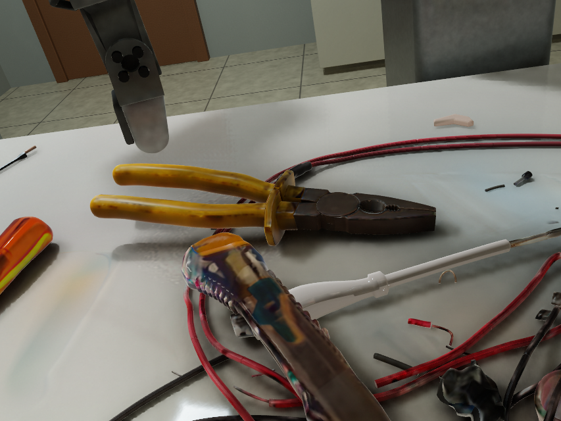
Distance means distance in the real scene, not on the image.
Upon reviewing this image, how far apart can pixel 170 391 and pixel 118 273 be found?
10.8cm

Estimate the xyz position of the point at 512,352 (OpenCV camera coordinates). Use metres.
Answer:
(0.103, 0.063, 0.237)

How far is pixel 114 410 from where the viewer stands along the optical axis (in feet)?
0.820

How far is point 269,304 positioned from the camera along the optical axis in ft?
0.828

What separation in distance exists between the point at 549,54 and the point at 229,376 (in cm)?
46.9

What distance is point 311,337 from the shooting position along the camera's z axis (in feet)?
0.771

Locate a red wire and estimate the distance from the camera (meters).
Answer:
(298, 168), 0.390 meters

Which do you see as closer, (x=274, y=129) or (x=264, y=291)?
(x=264, y=291)

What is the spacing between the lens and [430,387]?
0.756 feet

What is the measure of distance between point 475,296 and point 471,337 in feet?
0.101

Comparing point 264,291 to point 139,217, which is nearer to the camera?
point 264,291

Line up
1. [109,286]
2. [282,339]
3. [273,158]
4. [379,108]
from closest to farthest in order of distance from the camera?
[282,339]
[109,286]
[273,158]
[379,108]

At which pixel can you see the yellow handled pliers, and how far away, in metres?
(306, 212), 0.322 metres

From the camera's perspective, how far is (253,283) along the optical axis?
262 mm

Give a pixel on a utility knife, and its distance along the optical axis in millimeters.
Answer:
(283, 323), 243 millimeters

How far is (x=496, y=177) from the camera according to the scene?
0.352 m

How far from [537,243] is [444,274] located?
0.056 m

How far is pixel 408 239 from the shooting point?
315 mm

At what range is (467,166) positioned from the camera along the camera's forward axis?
369 millimetres

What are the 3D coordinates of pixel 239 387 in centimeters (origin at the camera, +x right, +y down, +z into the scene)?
(-1.9, 8.2, 24.8)
